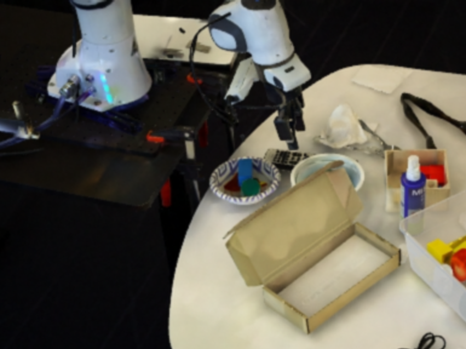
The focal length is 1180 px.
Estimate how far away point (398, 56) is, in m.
4.22
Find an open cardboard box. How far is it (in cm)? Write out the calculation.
Location: (295, 213)
Edges: (277, 196), (347, 303)
Size in pixels = sqrt((347 - 277)^2 + (303 - 196)^2) = 128 px
Actual size ≈ 24.6 cm
Distance = focal length * actual size / size in pixels = 1180 * 24.6 / 128 = 226.8 cm
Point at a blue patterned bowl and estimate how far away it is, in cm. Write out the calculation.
Location: (268, 173)
Edges: (209, 180), (280, 180)
Size in pixels = 280 - 209 = 71 px
Actual size ≈ 15.2 cm
Distance = focal length * actual size / size in pixels = 1180 * 15.2 / 71 = 252.6 cm
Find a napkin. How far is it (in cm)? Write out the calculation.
Location: (345, 125)
Edges: (328, 118), (364, 141)
Size in pixels = sqrt((364 - 328)^2 + (141 - 118)^2) = 43 px
Actual size ≈ 9.9 cm
Distance = focal length * actual size / size in pixels = 1180 * 9.9 / 43 = 271.7 cm
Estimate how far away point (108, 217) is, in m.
3.64
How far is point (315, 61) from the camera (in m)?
4.22
